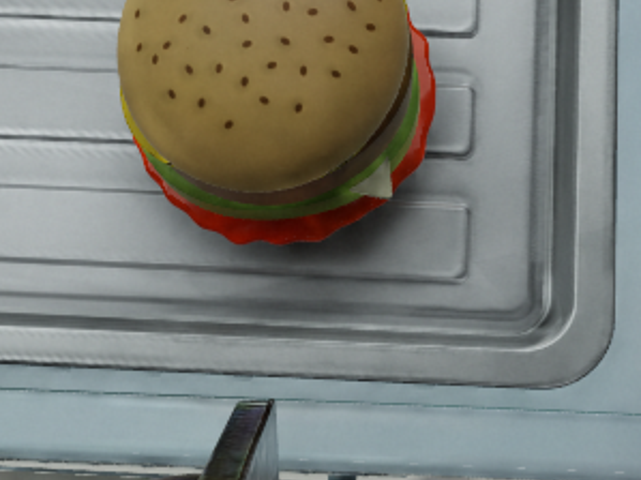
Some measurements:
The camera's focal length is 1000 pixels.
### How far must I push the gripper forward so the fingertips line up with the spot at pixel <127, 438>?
About 5.1 cm.

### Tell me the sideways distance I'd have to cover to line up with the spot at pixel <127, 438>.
Close to 8.0 cm left.

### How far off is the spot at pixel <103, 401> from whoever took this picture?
25.0 cm.

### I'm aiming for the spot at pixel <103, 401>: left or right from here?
It's left for the spot at pixel <103, 401>.

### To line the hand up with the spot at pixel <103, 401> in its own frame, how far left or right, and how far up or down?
Move 8.6 cm left and 1.5 cm down.

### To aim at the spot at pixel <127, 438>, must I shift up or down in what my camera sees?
Shift down.

